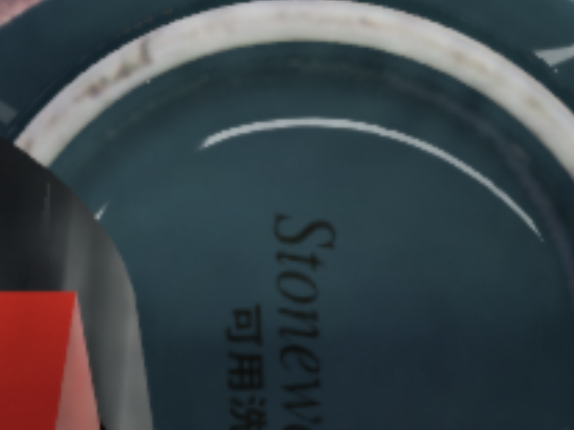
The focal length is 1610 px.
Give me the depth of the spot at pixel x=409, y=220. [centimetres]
10.5 centimeters.
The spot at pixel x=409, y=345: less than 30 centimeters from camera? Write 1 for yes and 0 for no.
1
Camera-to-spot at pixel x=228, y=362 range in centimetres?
10.8 centimeters.
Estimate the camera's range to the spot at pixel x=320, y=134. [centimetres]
10.4 centimeters.
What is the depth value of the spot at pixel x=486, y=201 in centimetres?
10.4 centimeters.
